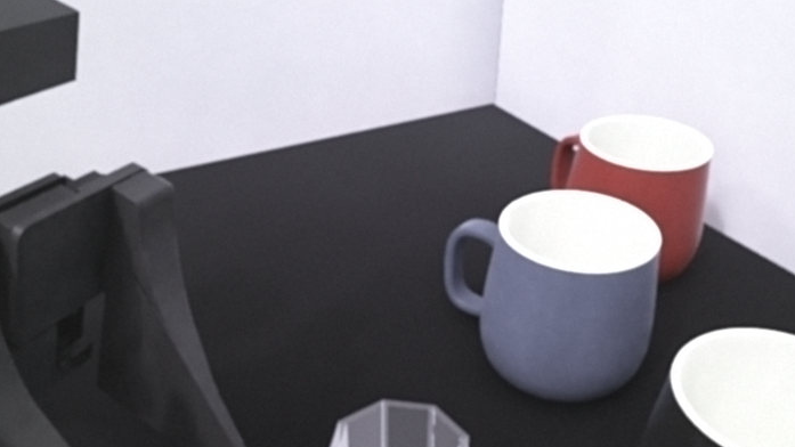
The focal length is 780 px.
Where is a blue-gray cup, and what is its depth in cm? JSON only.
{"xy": [581, 322], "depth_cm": 38.3}
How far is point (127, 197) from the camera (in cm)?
27.0
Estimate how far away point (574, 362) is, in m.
0.395
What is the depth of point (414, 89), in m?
0.732
